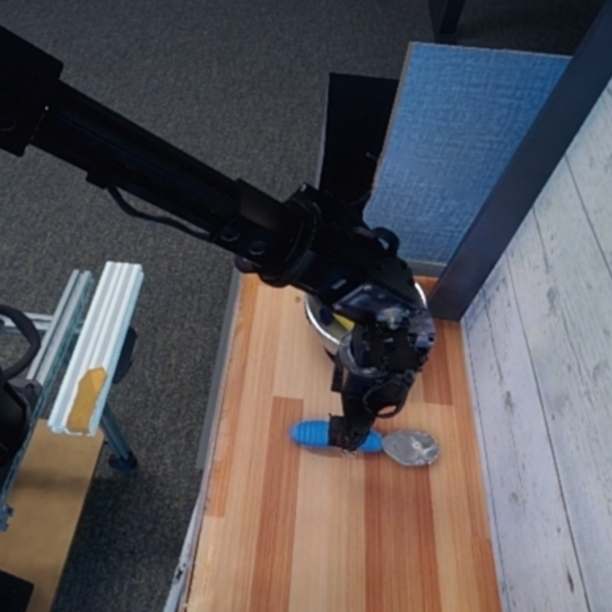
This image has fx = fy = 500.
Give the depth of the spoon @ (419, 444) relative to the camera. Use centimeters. 47.2
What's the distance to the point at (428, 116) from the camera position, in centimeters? 47.6
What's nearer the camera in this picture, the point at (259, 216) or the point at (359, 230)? point at (259, 216)
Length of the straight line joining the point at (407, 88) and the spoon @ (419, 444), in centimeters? 32.4
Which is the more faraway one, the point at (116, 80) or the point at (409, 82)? point at (116, 80)
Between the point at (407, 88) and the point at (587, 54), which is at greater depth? point at (407, 88)
